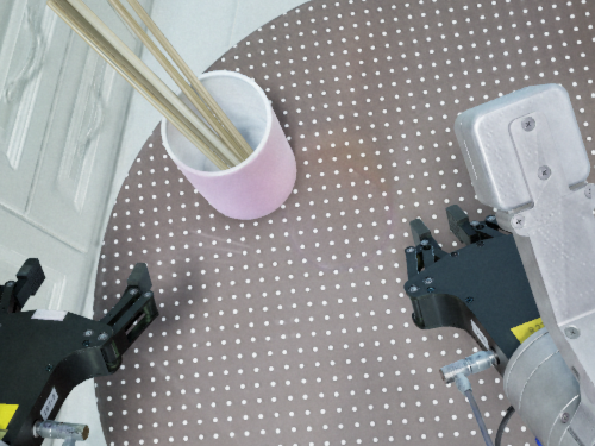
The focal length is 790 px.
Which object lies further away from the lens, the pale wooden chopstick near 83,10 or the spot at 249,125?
the spot at 249,125
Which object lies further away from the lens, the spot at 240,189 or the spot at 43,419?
the spot at 240,189
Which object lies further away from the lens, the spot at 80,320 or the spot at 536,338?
the spot at 80,320
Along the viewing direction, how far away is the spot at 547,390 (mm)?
347 mm
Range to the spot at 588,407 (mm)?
320 mm
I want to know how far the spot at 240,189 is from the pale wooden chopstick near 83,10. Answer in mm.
170 mm
